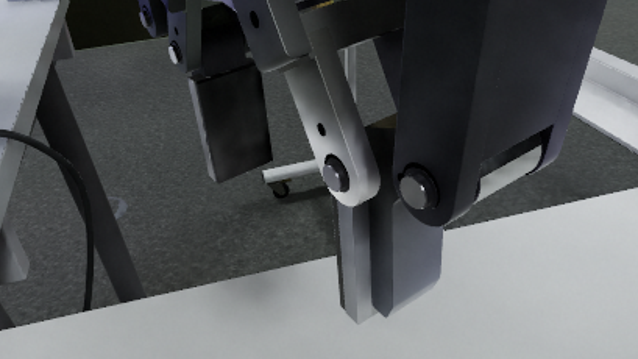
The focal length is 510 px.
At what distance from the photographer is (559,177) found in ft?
5.163

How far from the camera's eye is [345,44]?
8.5cm

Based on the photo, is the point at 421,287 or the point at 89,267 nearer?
the point at 421,287

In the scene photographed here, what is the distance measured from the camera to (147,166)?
1.702 meters

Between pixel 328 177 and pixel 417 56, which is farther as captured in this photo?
pixel 328 177

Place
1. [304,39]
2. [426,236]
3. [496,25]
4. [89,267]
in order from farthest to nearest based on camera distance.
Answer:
[89,267], [426,236], [304,39], [496,25]

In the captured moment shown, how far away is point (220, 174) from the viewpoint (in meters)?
0.167

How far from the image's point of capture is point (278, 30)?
0.079m

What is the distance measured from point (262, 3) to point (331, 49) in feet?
0.043

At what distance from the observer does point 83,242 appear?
1.389 meters

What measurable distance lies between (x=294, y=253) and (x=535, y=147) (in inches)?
50.07

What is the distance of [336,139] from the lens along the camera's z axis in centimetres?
8.7

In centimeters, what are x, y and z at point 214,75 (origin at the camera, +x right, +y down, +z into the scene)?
(-3.2, -3.1, 15.2)

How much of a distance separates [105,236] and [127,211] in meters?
0.708

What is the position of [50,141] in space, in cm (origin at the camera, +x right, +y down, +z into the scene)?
(-38.9, -5.6, 71.8)

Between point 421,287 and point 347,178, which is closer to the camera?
point 347,178

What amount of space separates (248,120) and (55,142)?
0.661 metres

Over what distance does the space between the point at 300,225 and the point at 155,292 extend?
0.421m

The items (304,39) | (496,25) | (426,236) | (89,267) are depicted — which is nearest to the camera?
(496,25)

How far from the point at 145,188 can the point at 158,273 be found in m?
0.404

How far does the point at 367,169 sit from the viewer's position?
8.7 cm

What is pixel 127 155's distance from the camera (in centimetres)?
176.5

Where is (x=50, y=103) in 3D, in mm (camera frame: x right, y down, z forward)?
(-372, -105, 685)
